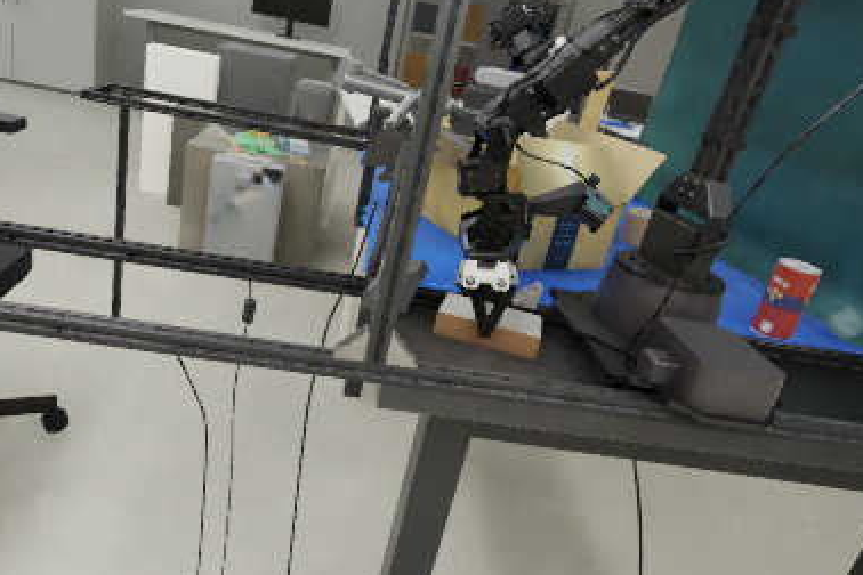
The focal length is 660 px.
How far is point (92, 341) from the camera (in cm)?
57.9
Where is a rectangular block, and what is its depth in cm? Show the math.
Position in the image: (450, 316)
Edge pixels: (438, 312), (540, 338)
Apparent size = √((540 − 438)² + (338 − 312)²) = 105 px
Actual size ≈ 11.2 cm
Distance = focal length × actual size ÷ apparent size = 660 × 11.2 ÷ 105 = 70.4 cm
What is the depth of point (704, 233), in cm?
68.4
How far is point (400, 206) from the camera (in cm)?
54.8
